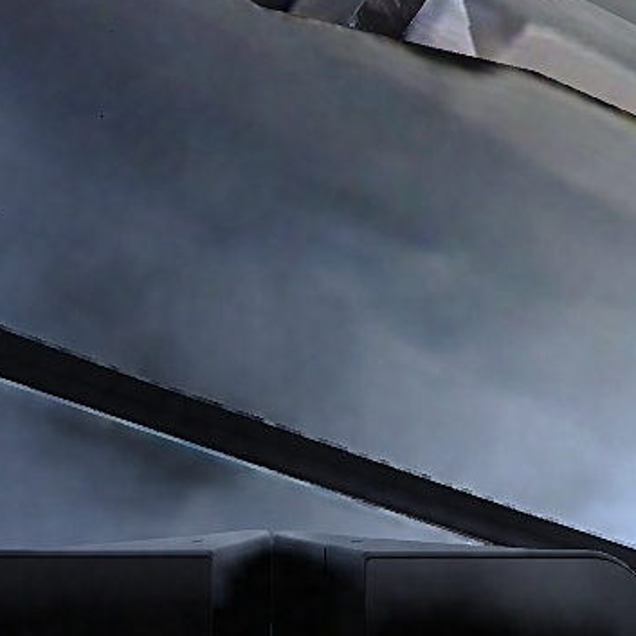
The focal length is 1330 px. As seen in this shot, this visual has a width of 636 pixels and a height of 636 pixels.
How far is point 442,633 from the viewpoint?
13.5 centimetres

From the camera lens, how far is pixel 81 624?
0.133m

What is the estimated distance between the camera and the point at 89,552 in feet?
0.435

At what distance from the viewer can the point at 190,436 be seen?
24.9 centimetres

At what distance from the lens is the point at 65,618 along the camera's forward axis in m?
0.133

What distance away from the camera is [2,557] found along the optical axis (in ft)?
0.430

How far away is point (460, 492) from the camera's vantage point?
26.8cm

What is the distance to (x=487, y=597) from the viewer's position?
0.135 m

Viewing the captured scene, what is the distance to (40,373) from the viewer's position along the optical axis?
0.798ft
